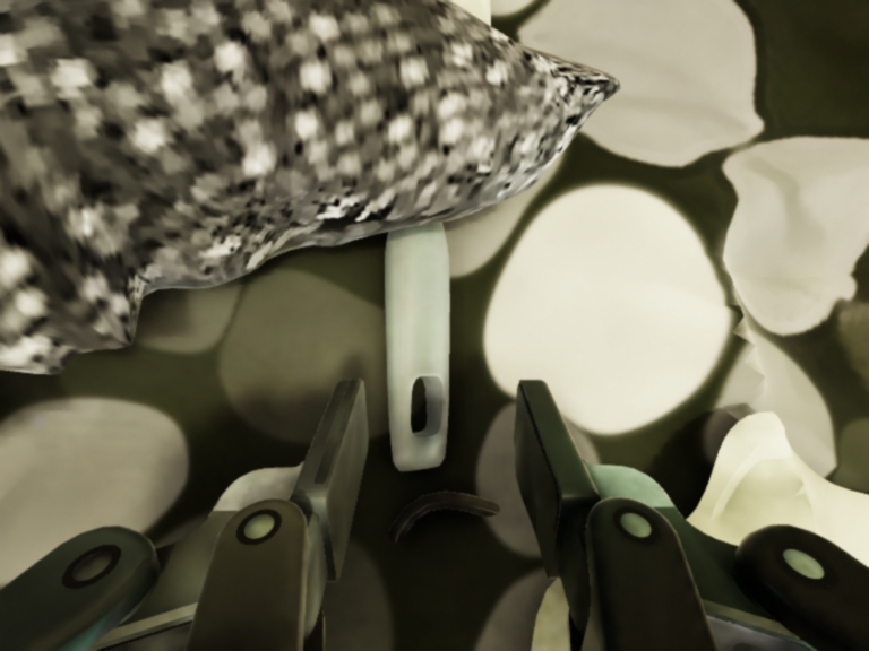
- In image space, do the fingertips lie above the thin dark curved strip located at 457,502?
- Yes
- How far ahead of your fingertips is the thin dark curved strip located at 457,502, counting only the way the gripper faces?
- 1.0 centimetres
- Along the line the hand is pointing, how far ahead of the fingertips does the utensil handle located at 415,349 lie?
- 3.5 centimetres
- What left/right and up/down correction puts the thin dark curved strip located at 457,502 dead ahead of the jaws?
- Right by 0.6 centimetres, then down by 4.4 centimetres
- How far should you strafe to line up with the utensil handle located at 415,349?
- Left by 0.8 centimetres
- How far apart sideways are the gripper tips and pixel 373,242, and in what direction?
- Left by 2.6 centimetres
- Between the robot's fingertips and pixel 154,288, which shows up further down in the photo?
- The robot's fingertips
